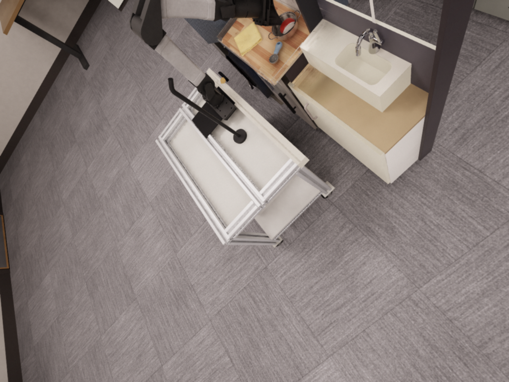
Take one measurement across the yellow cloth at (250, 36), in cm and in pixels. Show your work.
Physical span ≈ 10.6 cm
Edge pixels: (237, 47), (258, 30)
Span in the image = √((258 − 237)² + (47 − 30)²) = 27 px
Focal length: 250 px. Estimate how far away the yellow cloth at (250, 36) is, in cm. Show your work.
Depth = focal length × physical span ÷ span in the image = 250 × 10.6 ÷ 27 = 98.1 cm
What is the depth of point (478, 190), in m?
1.004
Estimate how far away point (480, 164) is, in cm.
101.5
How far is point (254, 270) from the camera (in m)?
1.431
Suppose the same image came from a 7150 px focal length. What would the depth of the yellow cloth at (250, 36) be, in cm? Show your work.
Depth = focal length × physical span ÷ span in the image = 7150 × 10.6 ÷ 27 = 2807.0 cm
